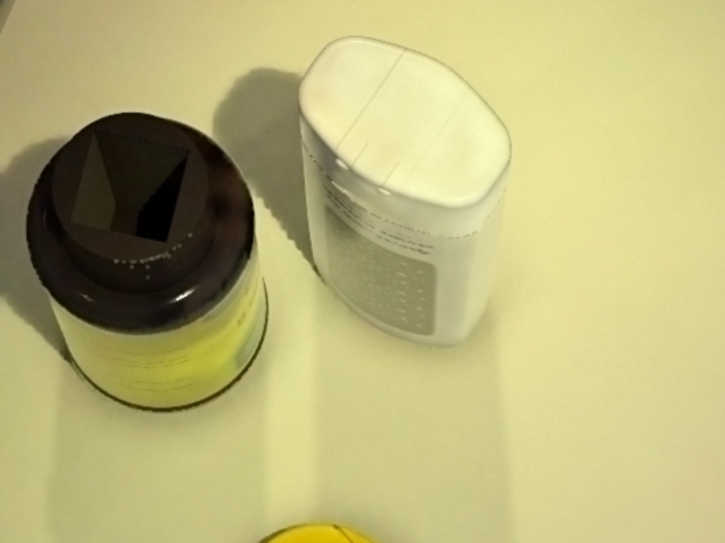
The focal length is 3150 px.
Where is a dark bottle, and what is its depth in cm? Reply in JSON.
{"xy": [182, 245], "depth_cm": 66.6}
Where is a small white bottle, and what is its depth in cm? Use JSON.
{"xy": [402, 303], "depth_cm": 73.4}
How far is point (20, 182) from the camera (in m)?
0.78
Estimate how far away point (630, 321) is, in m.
0.77
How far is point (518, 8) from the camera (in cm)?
79.1
